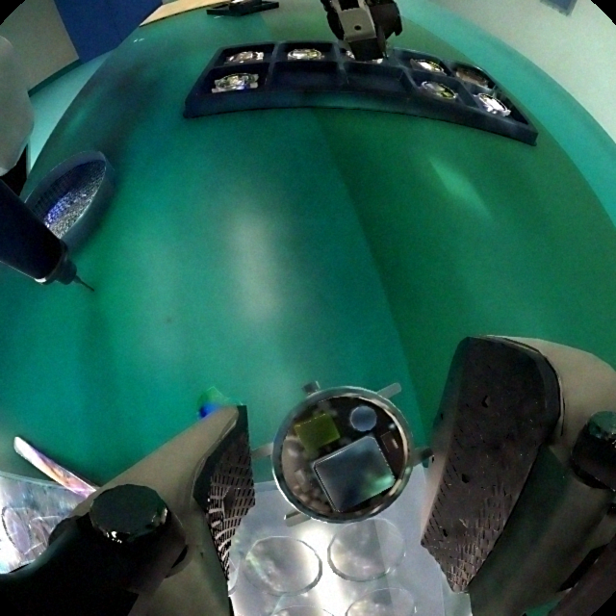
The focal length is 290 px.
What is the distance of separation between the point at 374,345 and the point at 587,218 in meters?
0.26

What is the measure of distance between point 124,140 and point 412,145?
25.1 centimetres

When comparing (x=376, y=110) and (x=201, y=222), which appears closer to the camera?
(x=201, y=222)

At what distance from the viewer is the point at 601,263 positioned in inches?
6.12

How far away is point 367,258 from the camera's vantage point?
0.494 ft

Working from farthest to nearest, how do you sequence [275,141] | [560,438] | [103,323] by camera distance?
1. [275,141]
2. [103,323]
3. [560,438]

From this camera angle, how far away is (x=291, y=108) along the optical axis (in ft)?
0.66

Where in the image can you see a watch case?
(365, 445)

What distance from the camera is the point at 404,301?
0.468 feet

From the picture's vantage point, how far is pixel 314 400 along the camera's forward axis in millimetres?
68

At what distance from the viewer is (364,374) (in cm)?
13.0

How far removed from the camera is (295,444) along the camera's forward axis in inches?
2.65

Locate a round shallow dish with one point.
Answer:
(77, 167)

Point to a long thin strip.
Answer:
(53, 470)

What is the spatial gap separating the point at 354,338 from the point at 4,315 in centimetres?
26.6

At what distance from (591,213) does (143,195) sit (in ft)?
1.30

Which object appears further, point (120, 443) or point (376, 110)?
point (376, 110)

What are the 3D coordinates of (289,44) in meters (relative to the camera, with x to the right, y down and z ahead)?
(-0.022, -0.308, 0.238)

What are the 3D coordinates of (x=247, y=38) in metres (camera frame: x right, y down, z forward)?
(-0.087, -0.391, 0.281)

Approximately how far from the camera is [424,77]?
0.22 metres
